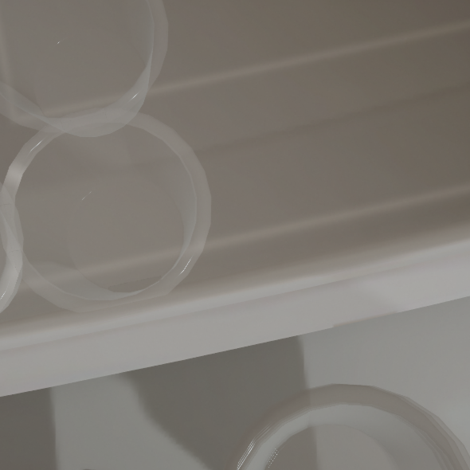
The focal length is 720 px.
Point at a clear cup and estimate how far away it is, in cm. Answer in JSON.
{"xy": [115, 211], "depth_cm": 18.2}
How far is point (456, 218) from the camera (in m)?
0.180
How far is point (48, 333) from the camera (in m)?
0.122
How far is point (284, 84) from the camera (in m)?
0.189
